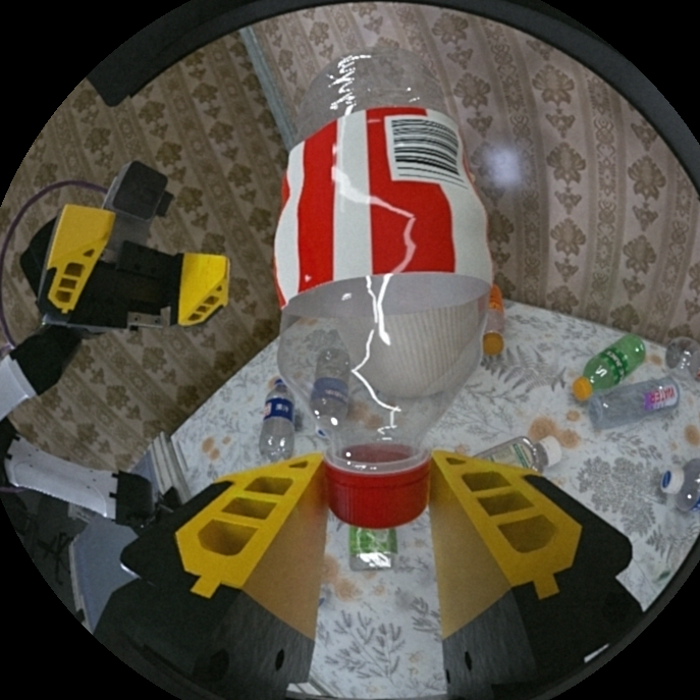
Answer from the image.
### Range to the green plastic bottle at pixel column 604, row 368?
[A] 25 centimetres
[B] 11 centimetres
A

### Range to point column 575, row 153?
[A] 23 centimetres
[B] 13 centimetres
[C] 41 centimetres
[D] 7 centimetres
A

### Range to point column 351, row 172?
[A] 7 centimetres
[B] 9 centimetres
A

